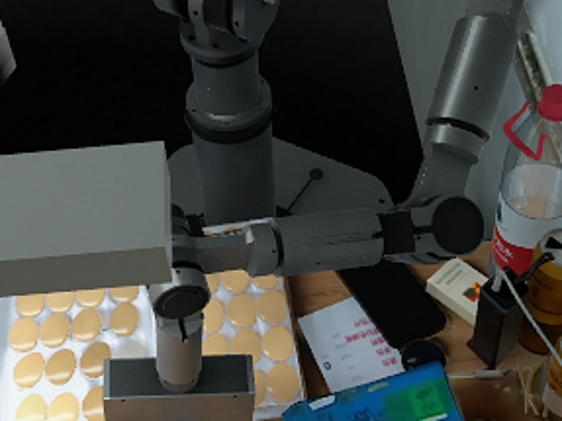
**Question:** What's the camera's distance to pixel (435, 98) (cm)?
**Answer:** Roughly 104cm from the viewpoint.

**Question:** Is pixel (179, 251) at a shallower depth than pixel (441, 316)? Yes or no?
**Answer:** yes

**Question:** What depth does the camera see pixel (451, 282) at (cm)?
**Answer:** Depth: 132cm.

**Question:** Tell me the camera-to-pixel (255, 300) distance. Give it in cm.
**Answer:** Roughly 128cm from the viewpoint.

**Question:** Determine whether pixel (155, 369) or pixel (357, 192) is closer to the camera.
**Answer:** That's pixel (155, 369).

